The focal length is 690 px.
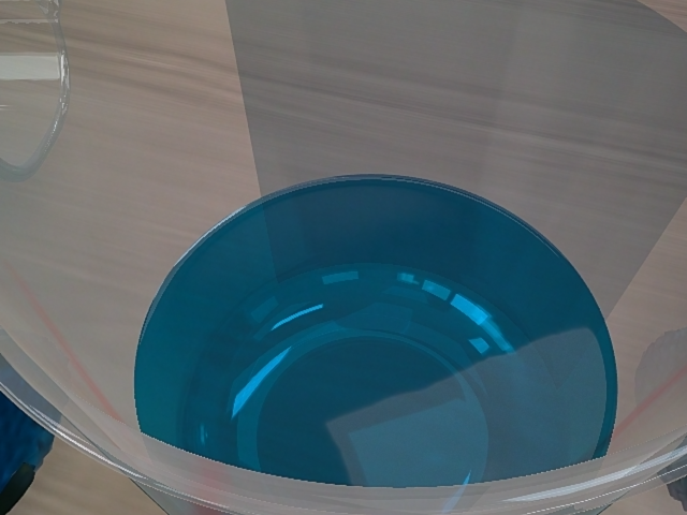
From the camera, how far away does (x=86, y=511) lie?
0.132 metres

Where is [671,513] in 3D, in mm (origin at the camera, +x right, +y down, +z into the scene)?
(62, 48, 131)

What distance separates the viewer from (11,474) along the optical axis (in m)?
0.097

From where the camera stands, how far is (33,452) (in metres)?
0.102

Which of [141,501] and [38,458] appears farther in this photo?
[141,501]

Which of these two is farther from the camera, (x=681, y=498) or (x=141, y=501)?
(x=141, y=501)

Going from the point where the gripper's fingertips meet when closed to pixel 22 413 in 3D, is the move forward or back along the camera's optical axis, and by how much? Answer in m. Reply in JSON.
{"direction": "back", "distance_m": 0.022}

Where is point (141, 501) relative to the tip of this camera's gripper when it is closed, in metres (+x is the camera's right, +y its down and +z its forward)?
(-0.041, 0.029, 0.013)

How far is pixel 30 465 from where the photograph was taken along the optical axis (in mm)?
102

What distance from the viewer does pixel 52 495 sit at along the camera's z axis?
0.134 m

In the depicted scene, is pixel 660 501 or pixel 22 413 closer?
pixel 22 413

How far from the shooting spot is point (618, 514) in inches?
5.15

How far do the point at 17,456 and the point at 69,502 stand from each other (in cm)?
4.0

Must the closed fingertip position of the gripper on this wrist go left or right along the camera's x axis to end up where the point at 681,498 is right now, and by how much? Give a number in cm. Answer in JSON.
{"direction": "right", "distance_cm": 4.7}

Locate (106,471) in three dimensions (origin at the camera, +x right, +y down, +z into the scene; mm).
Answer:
(-47, 42, 137)

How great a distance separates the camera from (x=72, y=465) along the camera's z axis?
138 millimetres

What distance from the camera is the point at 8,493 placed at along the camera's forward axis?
3.90 inches

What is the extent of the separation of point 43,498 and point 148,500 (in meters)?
0.020

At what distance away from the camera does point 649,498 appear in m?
0.133

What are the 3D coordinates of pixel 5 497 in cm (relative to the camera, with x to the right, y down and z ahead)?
(-4.8, 3.4, 9.9)

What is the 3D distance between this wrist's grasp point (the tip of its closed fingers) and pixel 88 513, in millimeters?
61

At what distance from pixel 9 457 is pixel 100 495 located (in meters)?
0.042

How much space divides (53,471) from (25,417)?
0.146 feet

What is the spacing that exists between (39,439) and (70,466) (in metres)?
0.039
